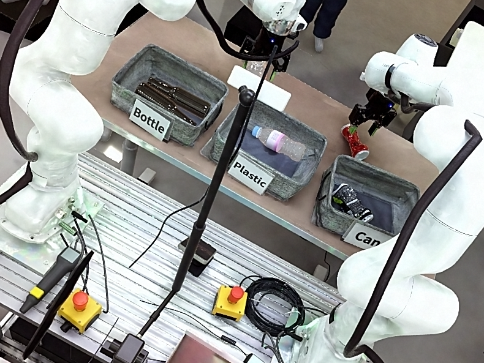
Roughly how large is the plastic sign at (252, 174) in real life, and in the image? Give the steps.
Real size ~ 11.6 cm
Opposite edges: (233, 163), (269, 184)
Apparent size = sqrt((269 - 233)**2 + (184 - 163)**2) = 42 px
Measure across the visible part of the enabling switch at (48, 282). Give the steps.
Real size ~ 18.5 cm
Opposite edges: (24, 313), (74, 250)
Apparent size = sqrt((74 - 24)**2 + (313 - 250)**2) = 80 px
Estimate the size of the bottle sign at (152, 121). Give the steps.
Real size ~ 12.4 cm
Opposite edges: (132, 109), (170, 131)
Apparent size = sqrt((170 - 132)**2 + (131 - 109)**2) = 44 px
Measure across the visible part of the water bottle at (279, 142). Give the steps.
Real size ~ 15.7 cm
Opposite edges: (257, 131), (304, 155)
Apparent size = sqrt((304 - 257)**2 + (155 - 131)**2) = 53 px
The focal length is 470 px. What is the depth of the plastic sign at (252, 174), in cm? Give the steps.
Depth = focal length * real size / apparent size = 470 * 11.6 / 42 = 129.8 cm
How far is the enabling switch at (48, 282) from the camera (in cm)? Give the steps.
Depth = focal length * real size / apparent size = 470 * 18.5 / 80 = 108.7 cm
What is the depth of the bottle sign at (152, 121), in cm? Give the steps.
Depth = focal length * real size / apparent size = 470 * 12.4 / 44 = 132.5 cm
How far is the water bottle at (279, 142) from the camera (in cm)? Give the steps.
Depth = focal length * real size / apparent size = 470 * 15.7 / 53 = 139.2 cm
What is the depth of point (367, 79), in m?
1.208
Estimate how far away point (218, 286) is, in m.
1.283
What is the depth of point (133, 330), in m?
1.146
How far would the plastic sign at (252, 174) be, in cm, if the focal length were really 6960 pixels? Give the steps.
Depth = focal length * real size / apparent size = 6960 * 11.6 / 42 = 1922.3 cm
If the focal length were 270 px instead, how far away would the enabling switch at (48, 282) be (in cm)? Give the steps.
Depth = focal length * real size / apparent size = 270 * 18.5 / 80 = 62.4 cm
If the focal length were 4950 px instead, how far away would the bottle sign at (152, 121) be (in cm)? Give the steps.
Depth = focal length * real size / apparent size = 4950 * 12.4 / 44 = 1395.0 cm
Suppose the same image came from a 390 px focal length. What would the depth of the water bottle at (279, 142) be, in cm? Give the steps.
Depth = focal length * real size / apparent size = 390 * 15.7 / 53 = 115.5 cm
